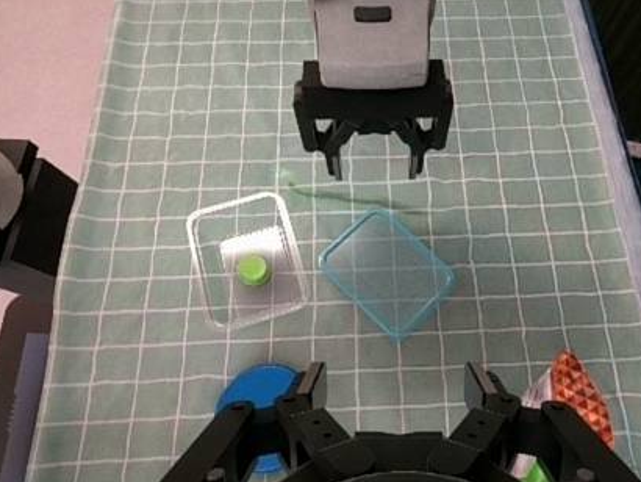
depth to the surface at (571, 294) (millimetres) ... 412
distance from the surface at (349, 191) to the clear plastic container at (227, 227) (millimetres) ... 154
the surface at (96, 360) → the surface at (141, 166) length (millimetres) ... 246
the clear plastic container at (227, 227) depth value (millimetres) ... 495
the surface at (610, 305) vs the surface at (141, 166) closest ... surface at (610, 305)
